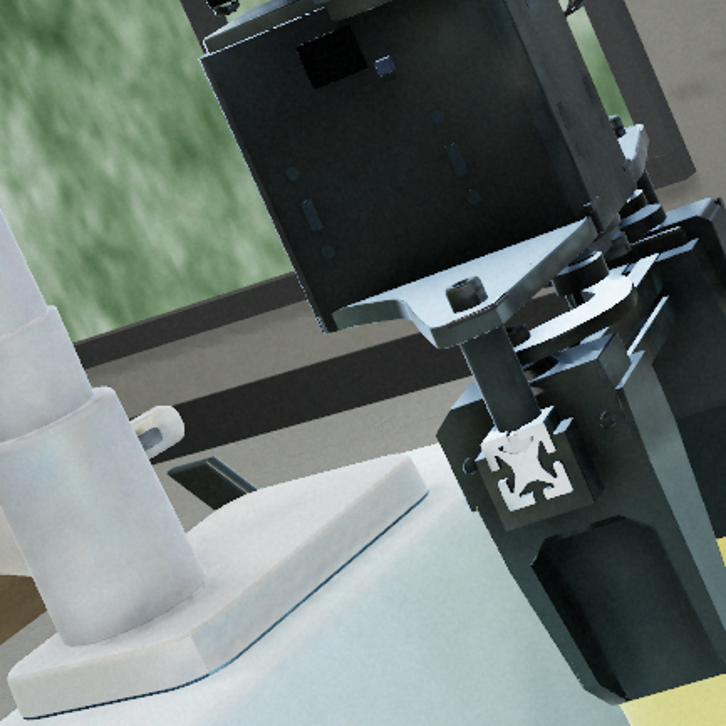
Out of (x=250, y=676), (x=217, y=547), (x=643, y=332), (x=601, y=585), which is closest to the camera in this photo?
(x=601, y=585)

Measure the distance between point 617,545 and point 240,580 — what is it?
136 millimetres

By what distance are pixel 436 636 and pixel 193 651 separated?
5.1 centimetres

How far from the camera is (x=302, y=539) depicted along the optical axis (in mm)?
522

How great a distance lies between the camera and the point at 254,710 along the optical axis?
476 mm

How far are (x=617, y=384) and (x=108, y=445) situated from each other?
158 millimetres

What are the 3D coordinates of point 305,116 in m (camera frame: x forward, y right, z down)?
(0.403, -0.008, -0.036)

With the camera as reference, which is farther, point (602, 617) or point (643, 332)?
point (643, 332)

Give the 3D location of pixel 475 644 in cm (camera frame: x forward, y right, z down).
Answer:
(52.6, 2.1, 5.3)

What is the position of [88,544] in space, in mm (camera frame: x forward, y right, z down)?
(508, -50, 33)

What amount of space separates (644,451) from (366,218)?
5.9 centimetres

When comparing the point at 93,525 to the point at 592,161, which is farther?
the point at 93,525

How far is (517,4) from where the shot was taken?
39.5 cm

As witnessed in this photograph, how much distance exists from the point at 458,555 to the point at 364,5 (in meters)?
0.164

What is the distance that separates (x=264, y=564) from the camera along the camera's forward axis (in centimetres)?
51.6

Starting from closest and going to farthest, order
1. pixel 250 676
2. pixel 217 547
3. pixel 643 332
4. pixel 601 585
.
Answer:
pixel 601 585
pixel 643 332
pixel 250 676
pixel 217 547

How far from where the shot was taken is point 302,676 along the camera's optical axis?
48.8 centimetres

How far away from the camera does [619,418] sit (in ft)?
1.225

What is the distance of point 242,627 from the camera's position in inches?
19.62

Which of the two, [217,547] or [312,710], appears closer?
[312,710]

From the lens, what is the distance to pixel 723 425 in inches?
17.45

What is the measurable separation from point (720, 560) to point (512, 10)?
0.082 metres

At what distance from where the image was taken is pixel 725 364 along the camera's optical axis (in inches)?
17.30
